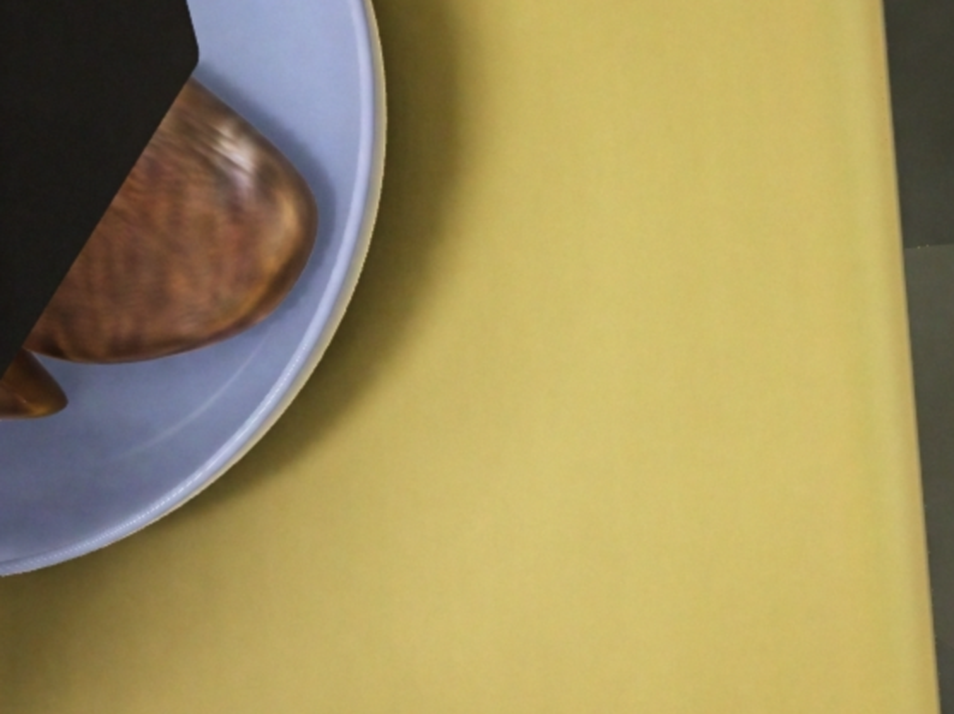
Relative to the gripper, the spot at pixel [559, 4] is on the left.
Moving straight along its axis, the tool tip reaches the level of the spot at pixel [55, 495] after 161 mm.
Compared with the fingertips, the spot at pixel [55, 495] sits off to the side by 153 mm to the left.
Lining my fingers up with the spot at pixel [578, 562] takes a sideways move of 24 mm to the left.
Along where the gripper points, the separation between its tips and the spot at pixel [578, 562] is 143 mm.
